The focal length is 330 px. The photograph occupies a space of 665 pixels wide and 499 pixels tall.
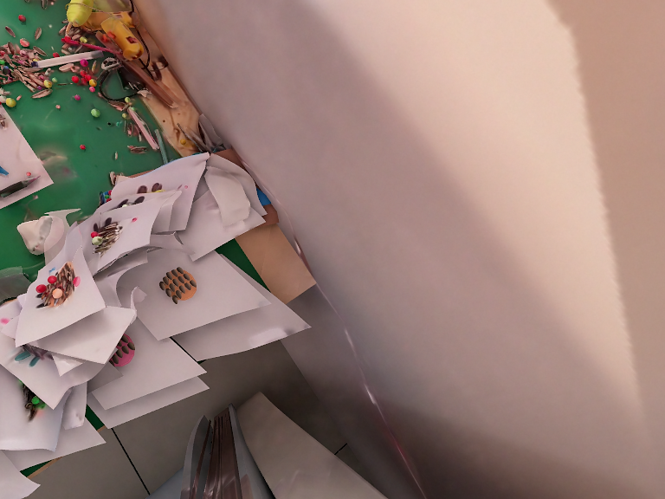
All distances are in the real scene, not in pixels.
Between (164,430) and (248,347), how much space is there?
0.841m

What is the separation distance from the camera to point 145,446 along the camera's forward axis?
102.8 cm

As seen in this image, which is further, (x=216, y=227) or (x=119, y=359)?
(x=216, y=227)

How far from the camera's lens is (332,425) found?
1252 mm

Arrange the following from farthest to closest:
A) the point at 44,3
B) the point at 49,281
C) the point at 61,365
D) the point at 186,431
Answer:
the point at 186,431 → the point at 44,3 → the point at 49,281 → the point at 61,365

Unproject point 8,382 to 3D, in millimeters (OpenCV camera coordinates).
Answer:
(-414, 167, 371)

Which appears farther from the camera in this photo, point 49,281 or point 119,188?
point 119,188

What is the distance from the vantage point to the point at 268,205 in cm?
56.3

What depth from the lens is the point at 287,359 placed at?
4.127 feet

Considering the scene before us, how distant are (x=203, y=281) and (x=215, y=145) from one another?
10.19 inches

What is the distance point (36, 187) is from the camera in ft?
1.555

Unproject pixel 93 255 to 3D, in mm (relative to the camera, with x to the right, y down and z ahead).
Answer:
(-342, 9, 426)

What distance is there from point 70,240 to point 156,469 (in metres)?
0.983

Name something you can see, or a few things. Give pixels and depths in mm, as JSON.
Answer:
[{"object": "brown stick", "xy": [138, 73], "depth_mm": 568}, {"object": "large white paper sheet", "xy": [19, 156], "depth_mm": 476}]

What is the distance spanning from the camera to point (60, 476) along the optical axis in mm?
931

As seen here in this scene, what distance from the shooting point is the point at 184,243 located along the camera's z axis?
49.1 cm

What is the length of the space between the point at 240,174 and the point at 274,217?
3.63 inches

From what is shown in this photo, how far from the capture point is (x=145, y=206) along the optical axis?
0.424m
